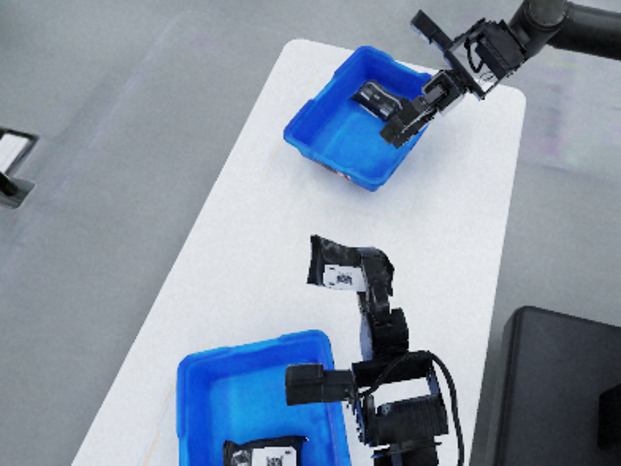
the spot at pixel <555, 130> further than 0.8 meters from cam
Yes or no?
Yes.
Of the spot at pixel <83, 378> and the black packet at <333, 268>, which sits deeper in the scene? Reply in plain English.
The spot at pixel <83, 378> is farther.
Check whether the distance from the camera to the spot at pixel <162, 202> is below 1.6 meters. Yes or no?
No.
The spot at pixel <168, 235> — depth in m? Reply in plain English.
About 1.93 meters.
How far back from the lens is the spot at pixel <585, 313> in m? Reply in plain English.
1.62 meters, roughly.
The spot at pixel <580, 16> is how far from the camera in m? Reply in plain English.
That's 0.75 meters.
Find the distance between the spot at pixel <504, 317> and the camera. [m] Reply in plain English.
It's 1.65 meters away.
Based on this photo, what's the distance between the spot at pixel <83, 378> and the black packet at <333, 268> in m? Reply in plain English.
The distance is about 1.28 meters.
